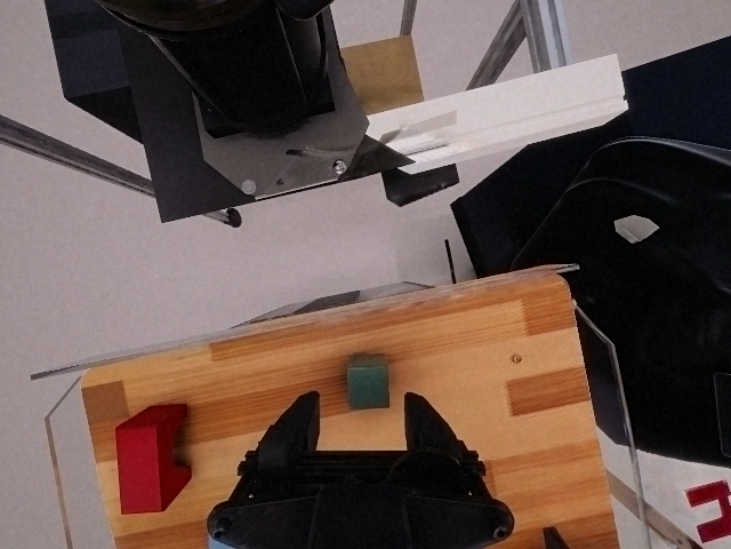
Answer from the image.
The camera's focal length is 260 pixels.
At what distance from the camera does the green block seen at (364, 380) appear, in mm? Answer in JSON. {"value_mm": 177}
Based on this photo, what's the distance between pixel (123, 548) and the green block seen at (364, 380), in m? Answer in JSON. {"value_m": 0.243}
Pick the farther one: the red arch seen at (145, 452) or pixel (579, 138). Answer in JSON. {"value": "pixel (579, 138)"}
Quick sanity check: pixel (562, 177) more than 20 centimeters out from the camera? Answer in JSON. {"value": true}
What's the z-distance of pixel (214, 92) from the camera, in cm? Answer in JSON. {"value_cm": 13.4}
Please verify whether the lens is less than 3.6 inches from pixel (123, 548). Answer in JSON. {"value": false}
